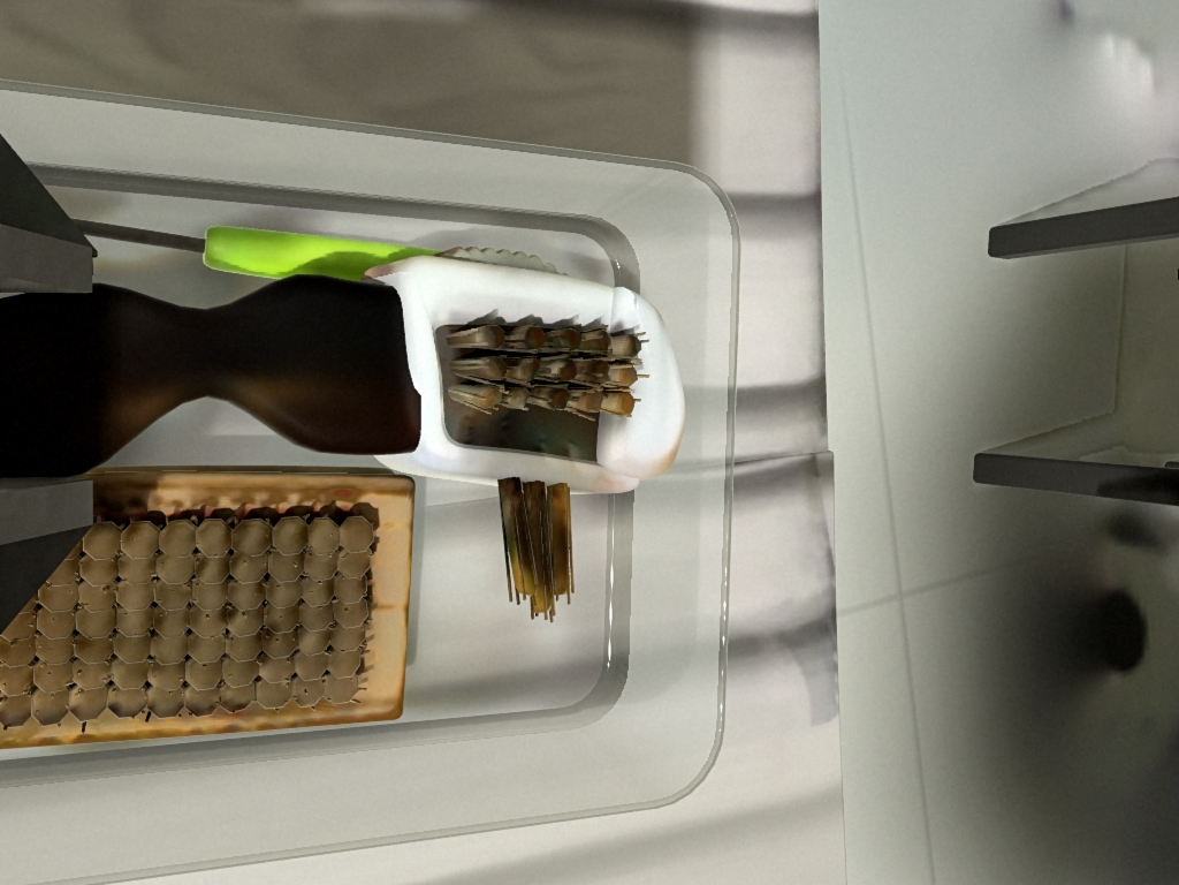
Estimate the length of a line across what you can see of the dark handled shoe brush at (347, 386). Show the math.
Real size ≈ 11.0 cm
Edge pixels: (7, 296), (665, 472)
Size in pixels = √((665 − 7)² + (472 − 296)²) = 681 px
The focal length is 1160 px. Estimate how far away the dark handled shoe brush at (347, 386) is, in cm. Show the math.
Distance from the camera = focal length × real size ÷ size in pixels = 1160 × 11.0 ÷ 681 = 18.7 cm
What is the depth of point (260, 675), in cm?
19.6
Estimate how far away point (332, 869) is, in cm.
23.8
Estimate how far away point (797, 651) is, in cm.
28.3
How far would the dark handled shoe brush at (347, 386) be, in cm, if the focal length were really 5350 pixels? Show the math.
Distance from the camera = focal length × real size ÷ size in pixels = 5350 × 11.0 ÷ 681 = 86.4 cm
